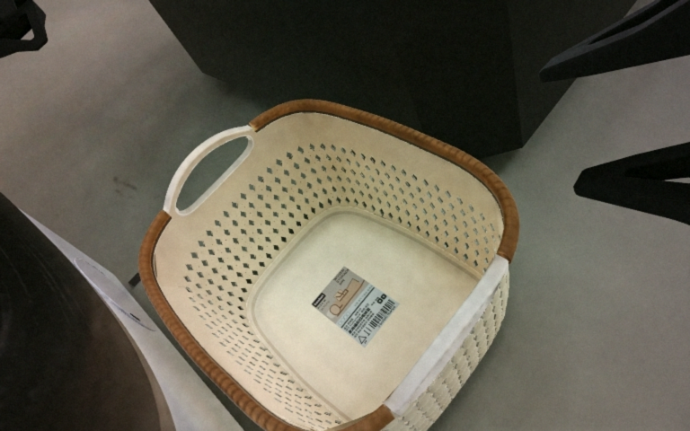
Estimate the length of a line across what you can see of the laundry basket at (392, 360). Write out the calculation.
Real size ≈ 30.7 cm
Edges: (165, 195), (487, 349)
Size in pixels = √((487 − 165)² + (349 − 195)²) = 357 px
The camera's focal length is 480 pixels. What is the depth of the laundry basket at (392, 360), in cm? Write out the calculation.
Distance = focal length × real size / size in pixels = 480 × 30.7 / 357 = 41.3 cm
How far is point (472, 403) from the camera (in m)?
0.40
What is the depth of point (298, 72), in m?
0.54
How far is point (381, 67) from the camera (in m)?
0.42
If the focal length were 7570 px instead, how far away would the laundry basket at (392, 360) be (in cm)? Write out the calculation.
Distance = focal length × real size / size in pixels = 7570 × 30.7 / 357 = 651.0 cm
